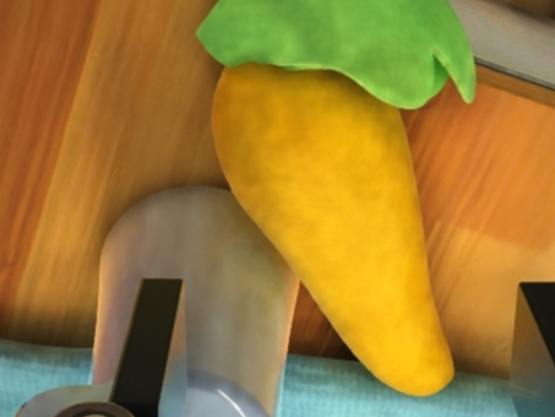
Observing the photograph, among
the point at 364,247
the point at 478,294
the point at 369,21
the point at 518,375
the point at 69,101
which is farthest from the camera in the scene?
the point at 478,294

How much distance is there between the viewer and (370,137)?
21.2cm

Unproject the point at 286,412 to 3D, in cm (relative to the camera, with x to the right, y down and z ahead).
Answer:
(0.2, 5.2, 27.5)

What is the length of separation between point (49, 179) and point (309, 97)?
0.080 meters

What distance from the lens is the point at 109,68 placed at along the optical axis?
24.3cm

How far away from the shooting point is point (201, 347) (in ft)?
0.690

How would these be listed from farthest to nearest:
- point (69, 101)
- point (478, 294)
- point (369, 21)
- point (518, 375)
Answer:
point (478, 294)
point (69, 101)
point (369, 21)
point (518, 375)

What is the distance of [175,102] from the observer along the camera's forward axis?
0.810 feet

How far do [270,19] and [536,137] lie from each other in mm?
82

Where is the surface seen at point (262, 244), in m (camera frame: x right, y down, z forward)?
(-0.003, 0.008, 0.249)

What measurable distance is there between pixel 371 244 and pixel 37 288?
0.306 ft

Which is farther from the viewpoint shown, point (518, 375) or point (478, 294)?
point (478, 294)

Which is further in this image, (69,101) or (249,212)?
(69,101)

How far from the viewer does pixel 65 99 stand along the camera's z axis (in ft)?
0.809

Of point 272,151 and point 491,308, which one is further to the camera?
point 491,308

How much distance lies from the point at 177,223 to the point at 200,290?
0.025m

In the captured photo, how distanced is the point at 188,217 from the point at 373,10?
7.1cm

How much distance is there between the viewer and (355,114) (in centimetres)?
20.9

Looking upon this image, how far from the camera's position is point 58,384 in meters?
0.264

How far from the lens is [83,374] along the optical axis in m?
0.263

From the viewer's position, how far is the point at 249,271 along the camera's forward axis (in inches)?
9.35

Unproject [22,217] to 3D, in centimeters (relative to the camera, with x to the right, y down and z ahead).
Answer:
(-6.1, 0.2, 26.2)
